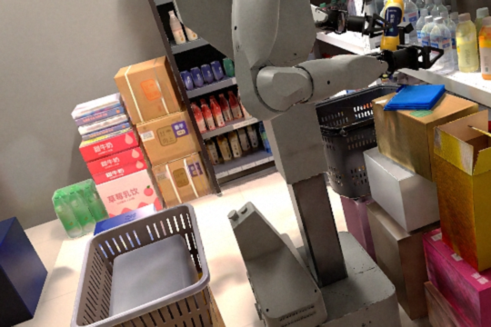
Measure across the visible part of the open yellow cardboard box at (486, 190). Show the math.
True span ≈ 50.2 cm
Opposite edges: (486, 109), (486, 268)
Span in pixels = 268 - 109 = 159 px
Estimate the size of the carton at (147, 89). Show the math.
True span ≈ 40.1 cm
Opposite edges: (140, 62), (156, 118)
Span in pixels = √((156 - 140)² + (118 - 62)²) = 58 px
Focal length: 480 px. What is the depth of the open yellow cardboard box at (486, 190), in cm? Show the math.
Depth = focal length × true span / span in pixels = 480 × 50.2 / 159 = 151.5 cm
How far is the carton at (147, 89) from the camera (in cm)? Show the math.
Depth = focal length × true span / span in pixels = 480 × 40.1 / 58 = 331.9 cm
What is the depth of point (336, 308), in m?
1.757
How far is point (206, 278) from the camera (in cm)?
106.3
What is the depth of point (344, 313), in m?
1.724
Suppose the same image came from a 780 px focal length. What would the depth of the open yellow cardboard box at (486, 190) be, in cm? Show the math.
Depth = focal length × true span / span in pixels = 780 × 50.2 / 159 = 246.3 cm
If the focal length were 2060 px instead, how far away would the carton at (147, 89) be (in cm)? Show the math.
Depth = focal length × true span / span in pixels = 2060 × 40.1 / 58 = 1424.2 cm
